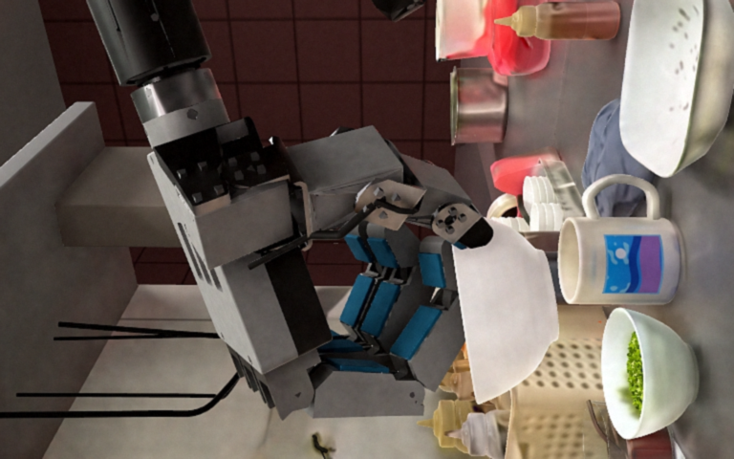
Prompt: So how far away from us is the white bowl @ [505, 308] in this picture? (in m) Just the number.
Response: 0.332

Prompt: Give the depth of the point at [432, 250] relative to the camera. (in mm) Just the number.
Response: 362

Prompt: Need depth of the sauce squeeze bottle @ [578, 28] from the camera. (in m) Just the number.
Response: 0.754

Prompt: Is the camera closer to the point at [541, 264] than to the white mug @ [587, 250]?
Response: yes

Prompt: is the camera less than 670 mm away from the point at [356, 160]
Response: yes

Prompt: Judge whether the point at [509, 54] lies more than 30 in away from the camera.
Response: yes

